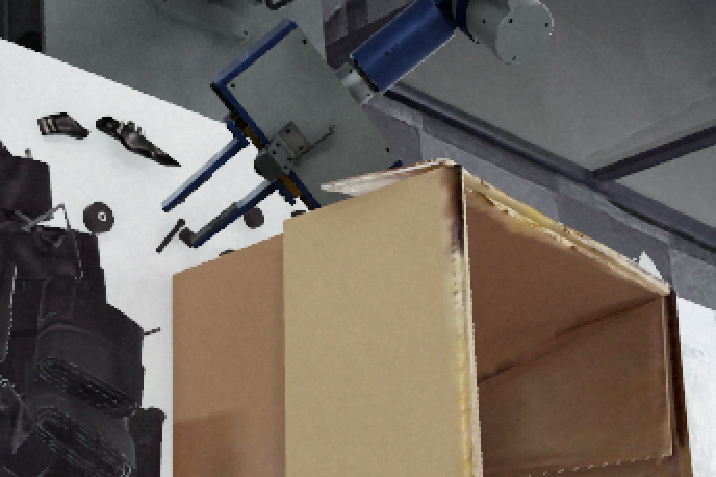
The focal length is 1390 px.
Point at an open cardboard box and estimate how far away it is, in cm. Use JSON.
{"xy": [465, 455], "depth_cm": 94.1}
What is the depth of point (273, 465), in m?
1.082
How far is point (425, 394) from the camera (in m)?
0.973
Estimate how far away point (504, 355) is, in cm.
131.0
